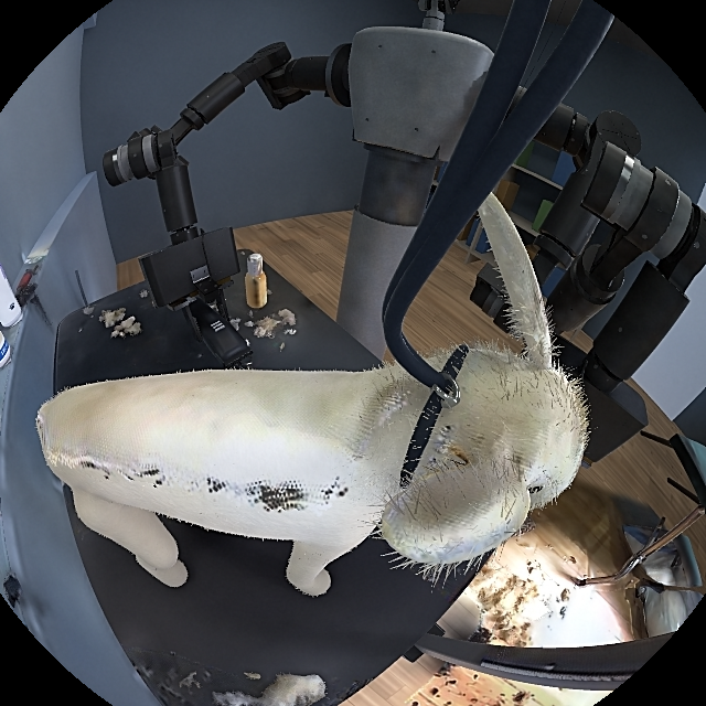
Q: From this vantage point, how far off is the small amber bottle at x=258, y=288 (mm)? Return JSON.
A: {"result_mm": 534}
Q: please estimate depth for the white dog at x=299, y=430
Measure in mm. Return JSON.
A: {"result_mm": 145}
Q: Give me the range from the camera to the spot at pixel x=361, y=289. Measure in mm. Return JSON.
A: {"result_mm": 731}
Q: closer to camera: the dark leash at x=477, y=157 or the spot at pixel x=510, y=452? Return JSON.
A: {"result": "dark leash at x=477, y=157"}
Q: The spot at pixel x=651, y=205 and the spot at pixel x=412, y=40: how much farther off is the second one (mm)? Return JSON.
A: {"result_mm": 207}
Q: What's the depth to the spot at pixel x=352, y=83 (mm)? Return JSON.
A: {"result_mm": 422}
